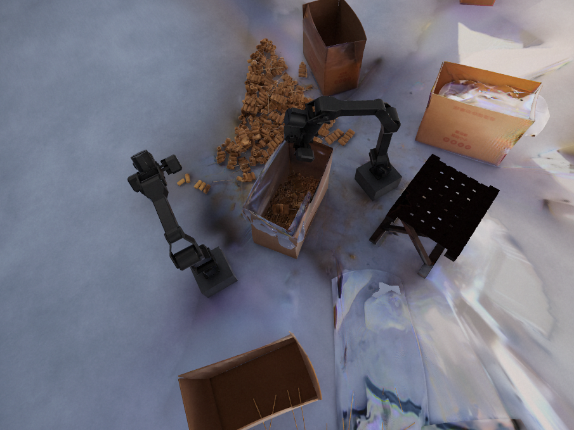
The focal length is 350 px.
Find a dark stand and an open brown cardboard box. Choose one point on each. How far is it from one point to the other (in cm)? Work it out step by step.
Dark stand: at (456, 233), depth ≈ 117.5 cm
Open brown cardboard box: at (224, 406), depth ≈ 127.2 cm
Gap in the image plane ≈ 101.1 cm
Depth gap = 127.2 − 117.5 = 9.7 cm
Distance = √(gap in the image plane² + depth gap²) = √(101.1² + 9.7²) = 101.6 cm
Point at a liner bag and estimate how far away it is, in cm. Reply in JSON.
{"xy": [261, 194], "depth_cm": 137.8}
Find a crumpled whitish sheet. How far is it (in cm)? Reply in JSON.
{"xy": [362, 366], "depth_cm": 128.3}
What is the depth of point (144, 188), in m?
1.087
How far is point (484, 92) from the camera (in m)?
1.470
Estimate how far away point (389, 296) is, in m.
1.392
